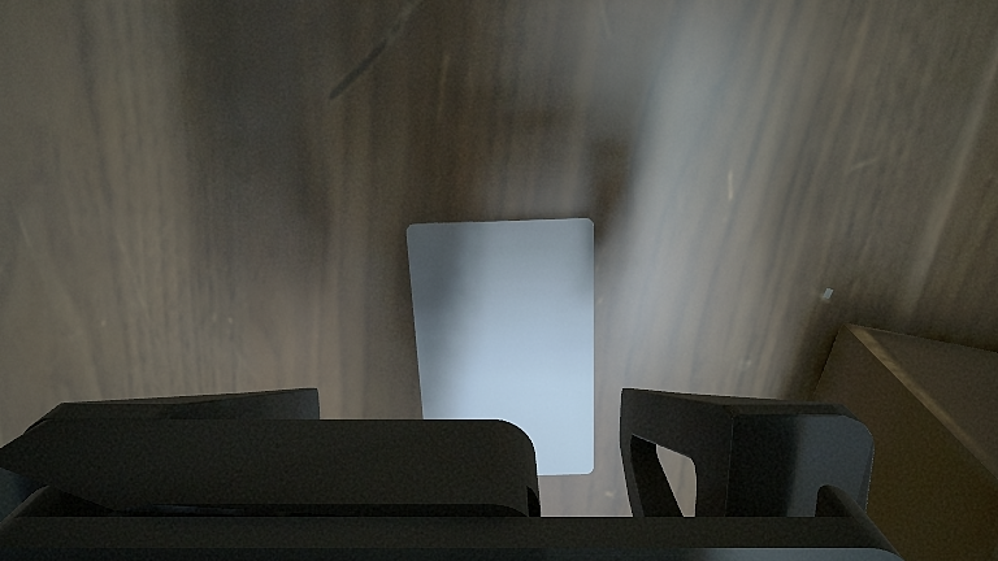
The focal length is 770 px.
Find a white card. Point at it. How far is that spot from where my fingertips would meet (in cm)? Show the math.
Where the fingertips would meet: pixel (470, 415), depth ≈ 18.5 cm
White card: pixel (503, 316), depth ≈ 23.1 cm
Ahead = object depth − fingertip depth = 23.1 − 18.5 = 4.6 cm
Right of the fingertips ≈ 0.8 cm
Down from the fingertips ≈ -2.2 cm
Total distance = √(ahead² + right² + down²) = √(4.6² + 0.8² + (-2.2)²) = 5.2 cm
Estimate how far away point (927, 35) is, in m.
0.202
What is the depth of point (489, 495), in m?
0.086
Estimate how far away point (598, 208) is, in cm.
22.1
